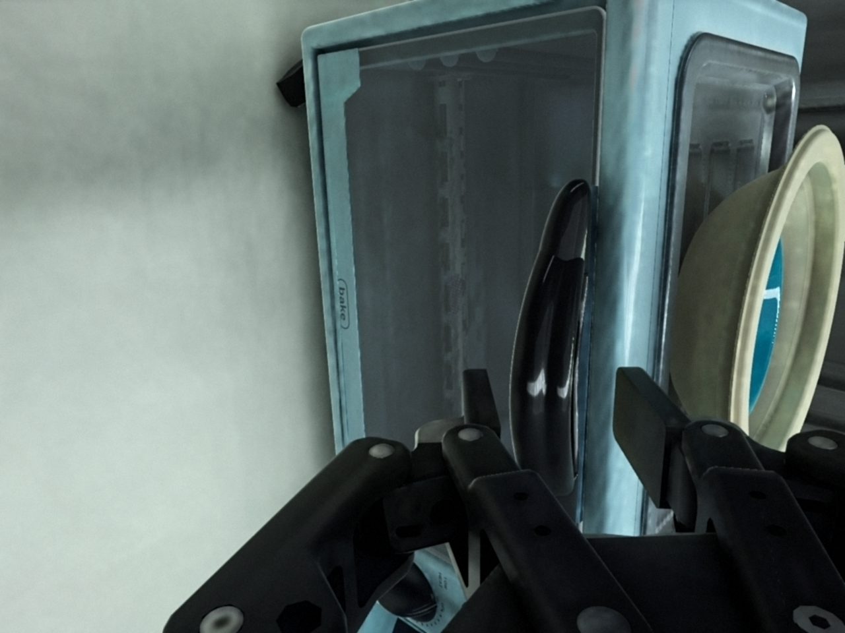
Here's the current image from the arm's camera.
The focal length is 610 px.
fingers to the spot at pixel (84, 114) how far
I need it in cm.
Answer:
Measured from the fingertips, the spot at pixel (84, 114) is 22.5 cm away.
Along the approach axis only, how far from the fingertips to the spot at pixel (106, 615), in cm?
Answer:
Along the gripper's pointing direction, the spot at pixel (106, 615) lies ahead of the fingertips by 8.3 cm.
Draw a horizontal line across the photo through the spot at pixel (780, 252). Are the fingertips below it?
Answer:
Yes.
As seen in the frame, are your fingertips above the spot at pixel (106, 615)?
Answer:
Yes.
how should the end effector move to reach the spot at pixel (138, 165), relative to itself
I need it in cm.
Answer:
Getting the fingertips onto the spot at pixel (138, 165) requires moving 16.6 cm to the left, 5.8 cm up and 12.3 cm forward.
